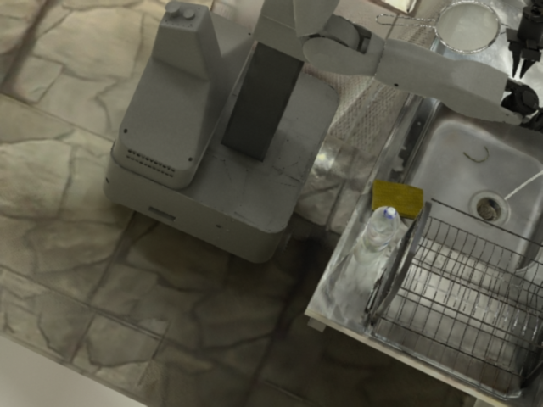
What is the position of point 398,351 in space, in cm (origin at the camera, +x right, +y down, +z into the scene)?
(27.4, 32.0, 407.7)

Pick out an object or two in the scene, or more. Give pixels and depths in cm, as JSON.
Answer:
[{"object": "wire dish rack", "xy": [411, 237], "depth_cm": 399.7}, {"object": "clear bottle", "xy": [381, 236], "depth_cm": 402.8}, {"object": "mesh strainer", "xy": [482, 24], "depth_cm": 449.2}]

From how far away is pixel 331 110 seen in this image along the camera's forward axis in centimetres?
508.7

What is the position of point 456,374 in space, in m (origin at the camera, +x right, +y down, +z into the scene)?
(0.400, 0.371, 4.088)

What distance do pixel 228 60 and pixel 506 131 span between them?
79.1cm

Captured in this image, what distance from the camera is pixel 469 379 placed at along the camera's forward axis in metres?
4.092

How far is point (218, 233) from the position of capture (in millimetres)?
4980

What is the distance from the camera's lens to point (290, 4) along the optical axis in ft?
14.099

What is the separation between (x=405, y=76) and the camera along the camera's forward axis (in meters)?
4.054

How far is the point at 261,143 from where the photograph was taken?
4900 mm

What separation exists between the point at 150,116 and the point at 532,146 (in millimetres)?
977

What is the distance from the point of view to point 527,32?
13.971 ft

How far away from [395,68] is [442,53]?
0.441 meters

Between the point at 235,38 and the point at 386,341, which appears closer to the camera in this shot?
the point at 386,341

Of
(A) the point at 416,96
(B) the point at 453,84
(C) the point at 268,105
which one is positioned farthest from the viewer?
(C) the point at 268,105

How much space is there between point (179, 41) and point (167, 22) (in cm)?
5.7

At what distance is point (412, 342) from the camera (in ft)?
13.471

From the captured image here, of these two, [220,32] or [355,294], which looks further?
[220,32]
